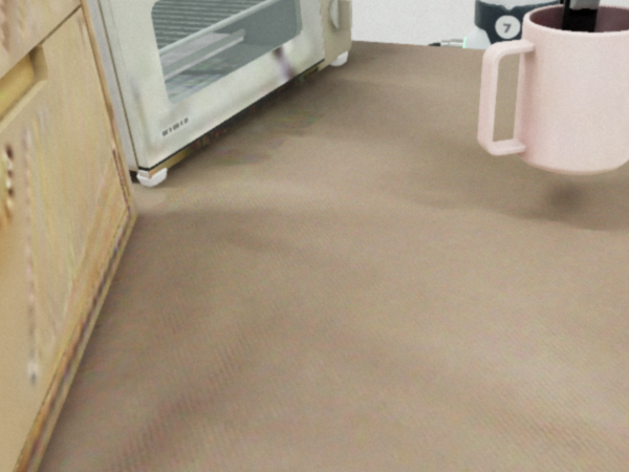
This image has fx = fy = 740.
The distance separating the pink cup at (588, 113) and the point at (29, 247) is roughly 34.1cm.
The pink cup at (588, 113) has a depth from the camera of 46.9cm.
Measured point to point, the point at (69, 90) and the point at (124, 340) are 16.0cm apart.
Measured point to point, the point at (195, 352) and the point at (319, 296) are 8.9cm apart.
